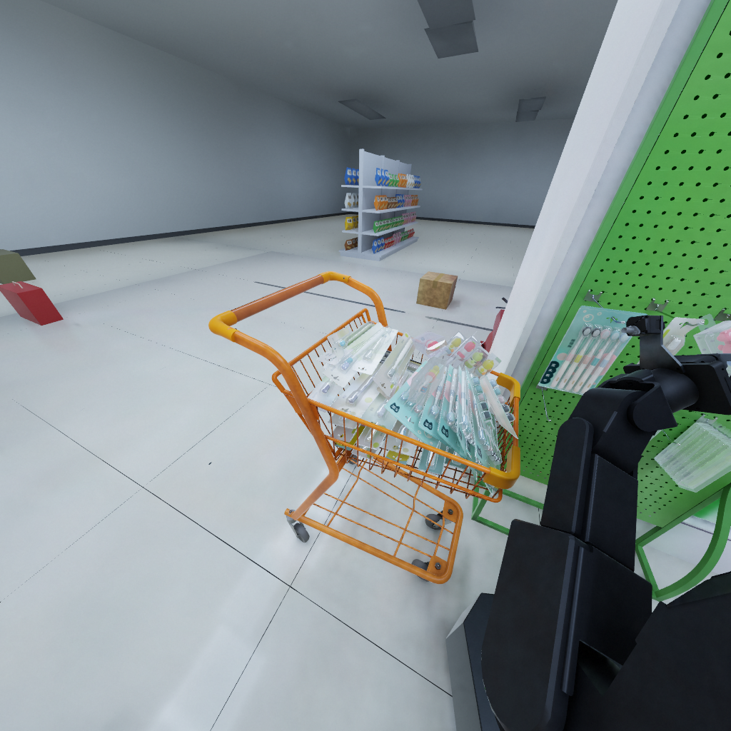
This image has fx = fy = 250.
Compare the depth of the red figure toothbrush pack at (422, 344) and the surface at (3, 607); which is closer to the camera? the red figure toothbrush pack at (422, 344)
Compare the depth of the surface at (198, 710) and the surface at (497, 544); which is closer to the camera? the surface at (198, 710)
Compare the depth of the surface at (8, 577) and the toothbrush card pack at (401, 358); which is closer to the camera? the toothbrush card pack at (401, 358)
